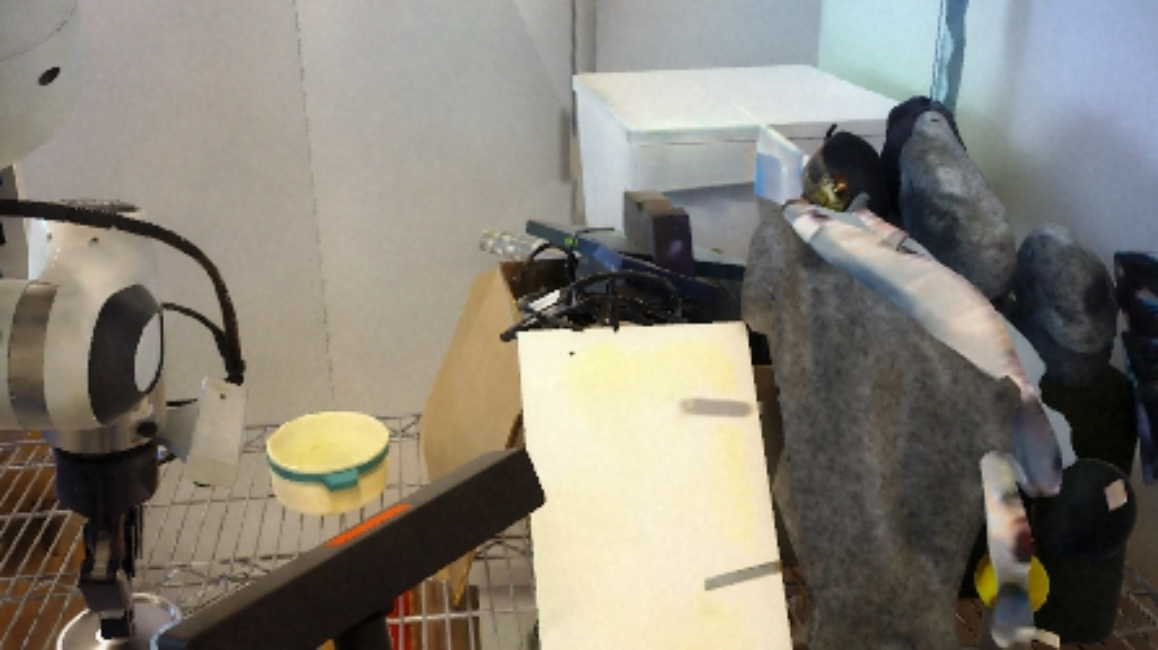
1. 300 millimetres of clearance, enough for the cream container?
Yes.
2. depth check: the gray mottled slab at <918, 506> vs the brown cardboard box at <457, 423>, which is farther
The brown cardboard box is the farther one.
